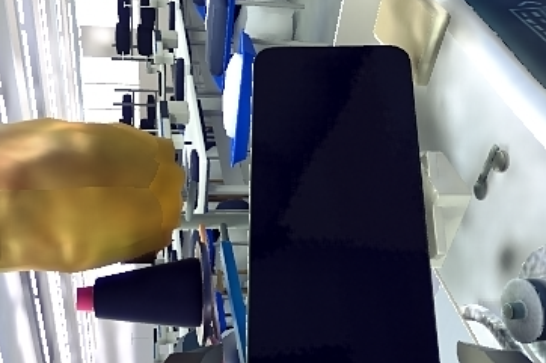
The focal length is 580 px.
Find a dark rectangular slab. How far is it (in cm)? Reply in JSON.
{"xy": [332, 273], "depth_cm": 23.5}
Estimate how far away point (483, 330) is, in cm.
23.8
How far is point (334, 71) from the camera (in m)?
0.271
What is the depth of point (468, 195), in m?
0.244
